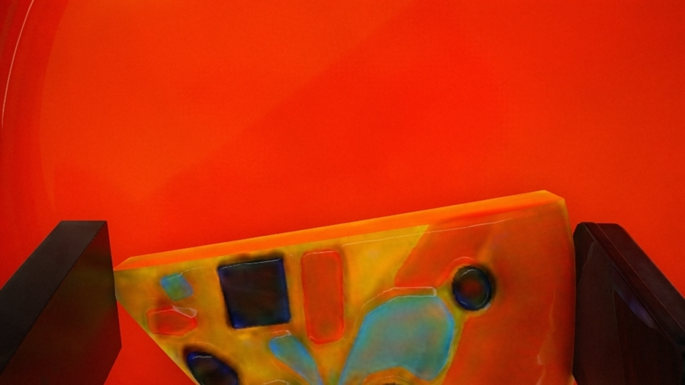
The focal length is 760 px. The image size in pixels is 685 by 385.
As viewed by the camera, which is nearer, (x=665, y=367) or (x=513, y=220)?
(x=665, y=367)

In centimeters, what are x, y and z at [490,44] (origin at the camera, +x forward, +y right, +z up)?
(15.5, 3.0, 3.0)

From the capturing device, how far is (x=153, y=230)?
16.0 centimetres

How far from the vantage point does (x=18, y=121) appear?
0.515 ft

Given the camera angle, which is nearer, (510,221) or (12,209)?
(510,221)

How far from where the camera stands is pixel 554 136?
0.16 m

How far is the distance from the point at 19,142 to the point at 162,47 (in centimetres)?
3.6

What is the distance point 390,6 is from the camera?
0.15m

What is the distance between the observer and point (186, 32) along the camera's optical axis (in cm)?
15.6

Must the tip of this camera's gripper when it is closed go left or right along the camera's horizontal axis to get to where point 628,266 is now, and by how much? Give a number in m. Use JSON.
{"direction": "right", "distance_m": 0.036}

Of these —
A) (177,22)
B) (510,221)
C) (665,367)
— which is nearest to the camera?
(665,367)

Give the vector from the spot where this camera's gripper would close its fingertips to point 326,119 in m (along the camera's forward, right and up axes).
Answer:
(0.036, -0.003, 0.026)

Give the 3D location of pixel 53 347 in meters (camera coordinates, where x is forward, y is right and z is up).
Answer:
(0.088, -0.034, -0.018)

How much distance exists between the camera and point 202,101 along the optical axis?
6.18 inches

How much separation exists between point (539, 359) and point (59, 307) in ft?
0.21

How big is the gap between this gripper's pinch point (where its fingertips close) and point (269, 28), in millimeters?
58

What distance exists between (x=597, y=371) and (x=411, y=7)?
0.08 m

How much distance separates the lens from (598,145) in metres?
0.16

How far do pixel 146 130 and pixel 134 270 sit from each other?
5.3 cm

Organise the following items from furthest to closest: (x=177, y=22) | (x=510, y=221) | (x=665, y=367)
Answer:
(x=177, y=22) > (x=510, y=221) > (x=665, y=367)

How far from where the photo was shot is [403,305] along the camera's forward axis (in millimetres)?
108

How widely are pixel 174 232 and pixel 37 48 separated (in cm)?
4.7

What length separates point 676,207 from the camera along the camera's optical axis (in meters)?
0.16

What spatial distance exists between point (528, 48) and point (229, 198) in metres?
0.07

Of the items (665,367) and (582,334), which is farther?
(582,334)

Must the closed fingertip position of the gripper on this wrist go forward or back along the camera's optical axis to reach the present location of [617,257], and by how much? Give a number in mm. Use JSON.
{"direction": "back", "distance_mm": 24}

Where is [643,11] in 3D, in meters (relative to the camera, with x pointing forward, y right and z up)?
(0.155, 0.062, 0.037)
